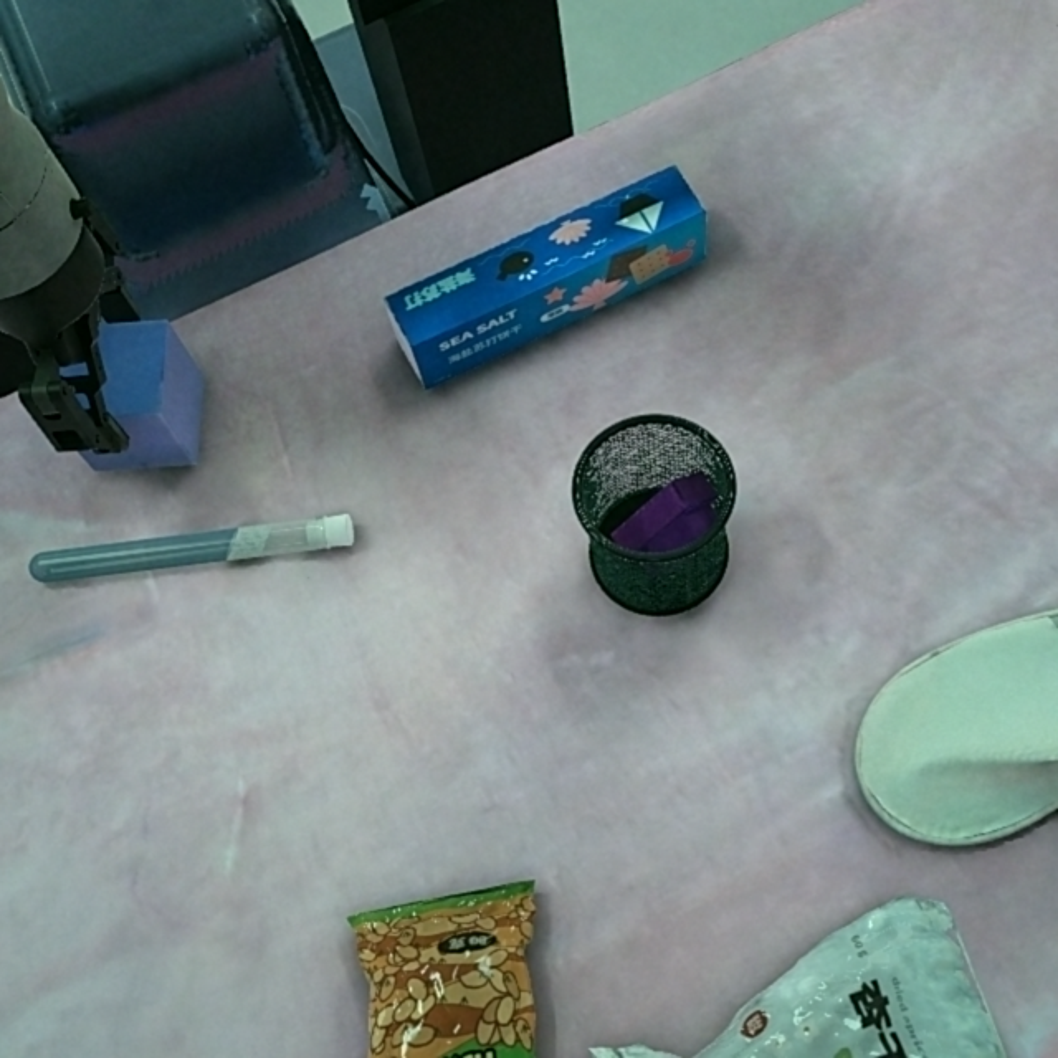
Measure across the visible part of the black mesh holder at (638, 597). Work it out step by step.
Real span ≈ 8.4 cm
Edge pixels: (575, 514), (730, 514)
Span in the image = 730 − 575 = 155 px
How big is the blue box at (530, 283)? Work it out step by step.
Real span ≈ 21.2 cm
Edge pixels: (400, 345), (700, 204)
Span in the image = √((700 − 400)² + (345 − 204)²) = 331 px
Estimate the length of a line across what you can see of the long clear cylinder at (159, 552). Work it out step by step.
Real span ≈ 19.1 cm
Edge pixels: (28, 568), (325, 532)
Span in the image = √((325 − 28)² + (568 − 532)²) = 299 px
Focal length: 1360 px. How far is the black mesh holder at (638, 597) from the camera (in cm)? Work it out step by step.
Distance from the camera = focal length × real span / span in the image = 1360 × 8.4 / 155 = 73.7 cm
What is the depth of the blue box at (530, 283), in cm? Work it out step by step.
Distance from the camera = focal length × real span / span in the image = 1360 × 21.2 / 331 = 87.1 cm
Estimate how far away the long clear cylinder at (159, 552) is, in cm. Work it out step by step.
Distance from the camera = focal length × real span / span in the image = 1360 × 19.1 / 299 = 86.9 cm
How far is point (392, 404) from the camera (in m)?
0.900
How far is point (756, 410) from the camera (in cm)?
86.8
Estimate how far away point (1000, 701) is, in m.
0.748
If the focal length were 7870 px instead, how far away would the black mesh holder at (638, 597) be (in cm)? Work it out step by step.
Distance from the camera = focal length × real span / span in the image = 7870 × 8.4 / 155 = 426.5 cm
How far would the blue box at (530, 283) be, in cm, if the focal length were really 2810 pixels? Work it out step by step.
Distance from the camera = focal length × real span / span in the image = 2810 × 21.2 / 331 = 180.0 cm
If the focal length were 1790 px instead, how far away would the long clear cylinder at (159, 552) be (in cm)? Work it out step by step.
Distance from the camera = focal length × real span / span in the image = 1790 × 19.1 / 299 = 114.3 cm
